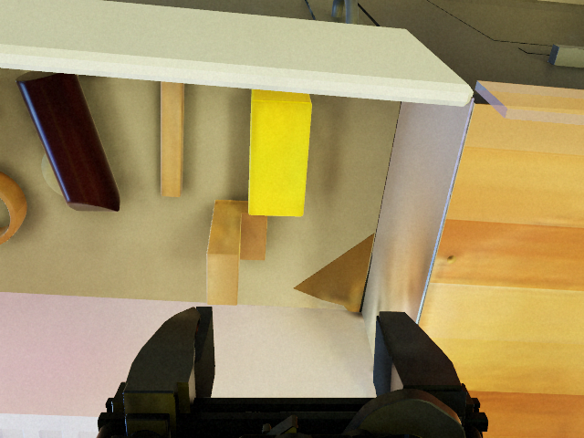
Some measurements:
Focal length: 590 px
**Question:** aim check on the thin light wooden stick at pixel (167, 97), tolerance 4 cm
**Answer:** No.

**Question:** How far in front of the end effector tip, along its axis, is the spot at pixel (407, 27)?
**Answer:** Looks like 28 cm.

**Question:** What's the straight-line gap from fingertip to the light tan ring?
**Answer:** My estimate: 19 cm.

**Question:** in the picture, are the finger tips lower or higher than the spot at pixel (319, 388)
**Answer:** The finger tips are higher in the picture.

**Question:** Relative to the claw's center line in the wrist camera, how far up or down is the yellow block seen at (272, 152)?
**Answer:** 4 cm up in the tool frame.

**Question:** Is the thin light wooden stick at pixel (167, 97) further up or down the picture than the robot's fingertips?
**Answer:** In the picture, the thin light wooden stick at pixel (167, 97) appears further up.

